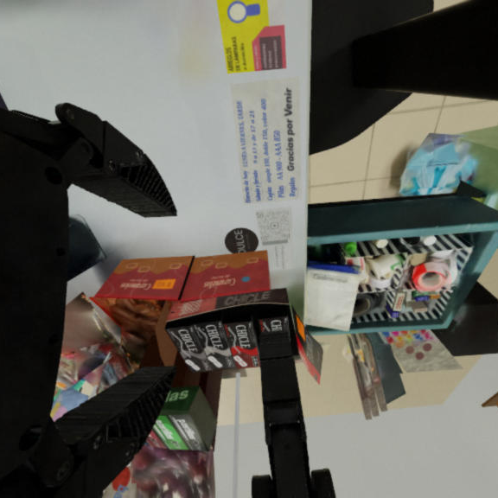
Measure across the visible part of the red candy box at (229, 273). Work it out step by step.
Physical size ≈ 10.8 cm
Opposite edges: (186, 280), (268, 268)
Apparent size = √((268 − 186)² + (280 − 268)²) = 83 px
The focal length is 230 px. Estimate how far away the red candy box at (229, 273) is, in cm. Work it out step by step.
Distance from the camera = focal length × physical size ÷ apparent size = 230 × 10.8 ÷ 83 = 29.9 cm
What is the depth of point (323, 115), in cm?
97.8
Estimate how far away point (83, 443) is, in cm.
8.7
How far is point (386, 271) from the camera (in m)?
0.421
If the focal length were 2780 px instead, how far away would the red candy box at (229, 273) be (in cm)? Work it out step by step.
Distance from the camera = focal length × physical size ÷ apparent size = 2780 × 10.8 ÷ 83 = 361.7 cm
